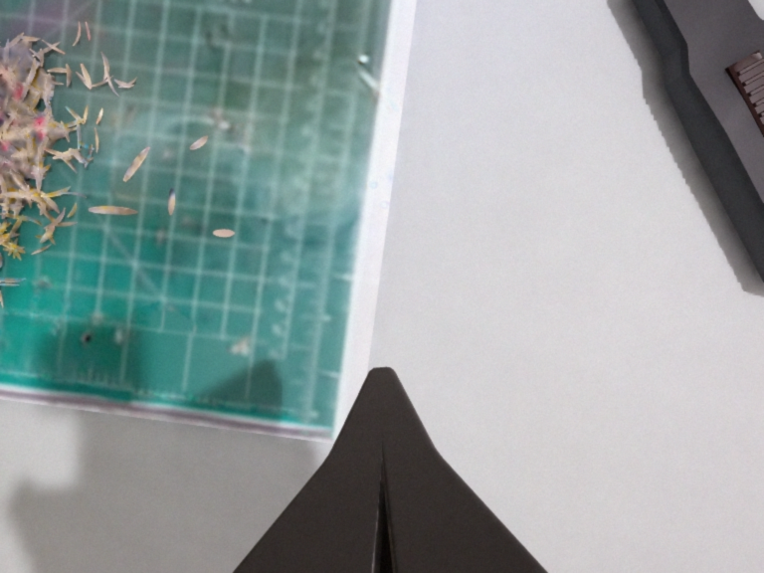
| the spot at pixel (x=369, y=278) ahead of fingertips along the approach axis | 9.5 centimeters. |
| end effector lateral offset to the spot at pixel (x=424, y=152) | Right 1.9 centimeters. |
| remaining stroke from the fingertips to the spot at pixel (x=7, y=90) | 13.1 centimeters. |
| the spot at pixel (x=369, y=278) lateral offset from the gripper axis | Left 0.3 centimeters. |
